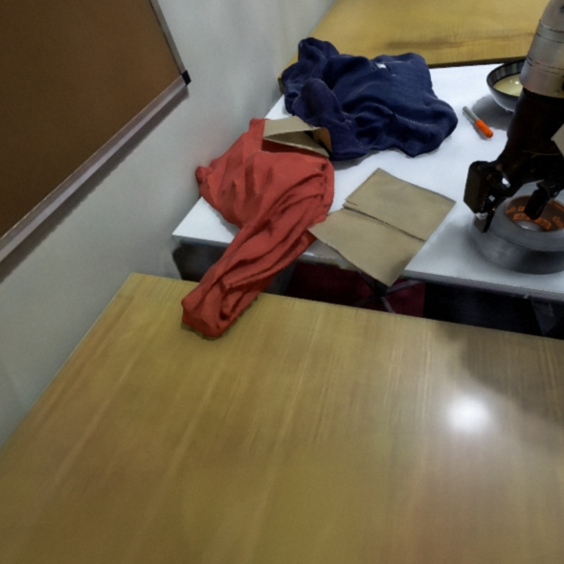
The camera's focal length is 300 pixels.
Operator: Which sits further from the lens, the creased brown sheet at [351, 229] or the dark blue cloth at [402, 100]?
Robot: Comparing the creased brown sheet at [351, 229] and the dark blue cloth at [402, 100], the more distant object is the dark blue cloth.
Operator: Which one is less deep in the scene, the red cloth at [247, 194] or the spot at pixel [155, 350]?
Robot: Of the red cloth at [247, 194] and the spot at pixel [155, 350], the lower depth value goes to the spot at pixel [155, 350].
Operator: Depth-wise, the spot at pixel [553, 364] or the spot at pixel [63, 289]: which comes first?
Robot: Between the spot at pixel [63, 289] and the spot at pixel [553, 364], the nearer to the camera turns out to be the spot at pixel [553, 364].
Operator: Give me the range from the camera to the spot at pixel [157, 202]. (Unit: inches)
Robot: The spot at pixel [157, 202] sits 24.7 in from the camera.
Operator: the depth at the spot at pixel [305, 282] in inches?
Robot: From the viewpoint of this photo, the spot at pixel [305, 282] is 55.1 in away.
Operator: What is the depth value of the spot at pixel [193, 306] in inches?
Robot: From the lens, the spot at pixel [193, 306] is about 17.5 in away.
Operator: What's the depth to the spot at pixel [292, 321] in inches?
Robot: Along the camera's viewing axis, the spot at pixel [292, 321] is 17.5 in out.
